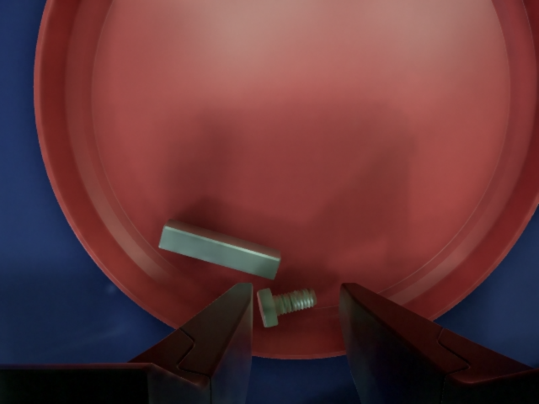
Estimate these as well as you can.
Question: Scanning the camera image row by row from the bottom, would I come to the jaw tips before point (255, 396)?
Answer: No.

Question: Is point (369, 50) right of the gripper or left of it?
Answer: Right.

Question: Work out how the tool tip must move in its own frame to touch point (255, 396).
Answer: 1.2 centimeters to the left, 4.1 centimeters down, 1.3 centimeters forward.

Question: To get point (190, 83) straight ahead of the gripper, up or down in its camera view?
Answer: Up.

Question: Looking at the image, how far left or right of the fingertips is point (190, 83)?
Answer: 2.8 centimeters to the left.

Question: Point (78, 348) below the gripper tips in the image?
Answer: Yes.

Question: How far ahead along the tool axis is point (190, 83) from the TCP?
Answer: 0.9 centimeters.

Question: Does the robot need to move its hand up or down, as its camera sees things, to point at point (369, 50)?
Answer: Up.

